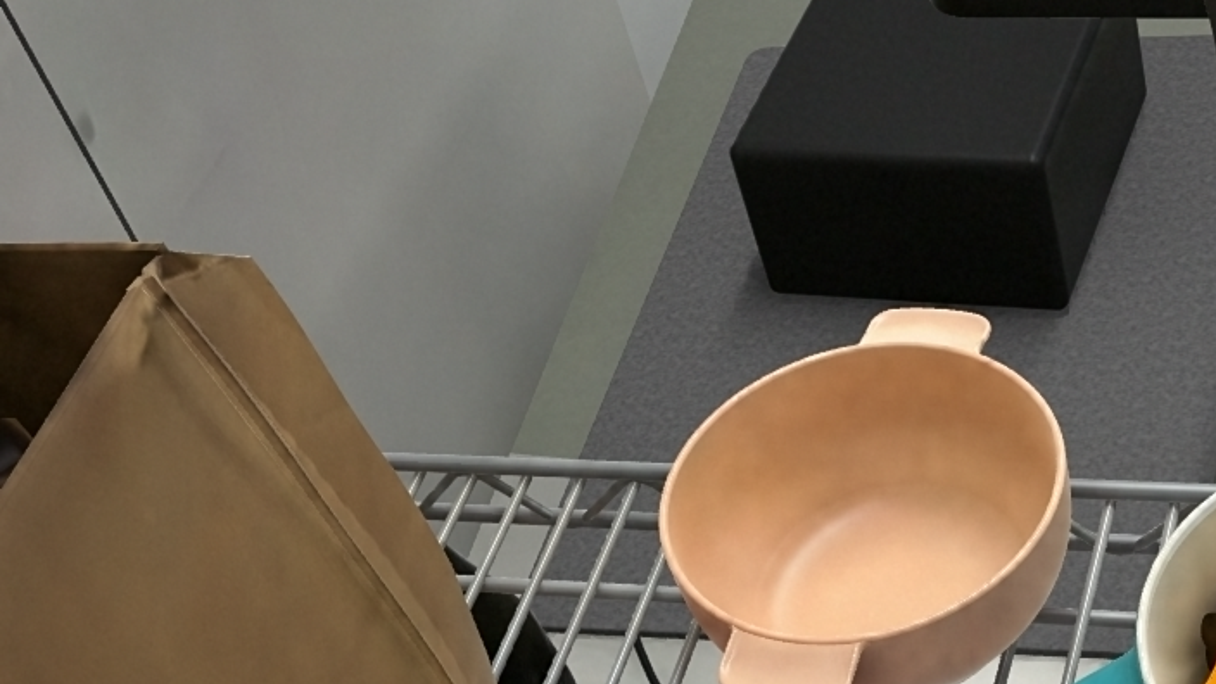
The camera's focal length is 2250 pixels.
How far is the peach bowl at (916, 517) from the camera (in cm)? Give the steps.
Real size ≈ 12.1 cm
Edges: (696, 620), (1056, 424)
Apparent size = √((1056 - 696)² + (620 - 424)²) = 410 px
Distance = focal length × real size / apparent size = 2250 × 12.1 / 410 = 66.4 cm
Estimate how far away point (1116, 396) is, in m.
1.779
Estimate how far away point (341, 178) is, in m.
1.617
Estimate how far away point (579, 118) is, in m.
2.036
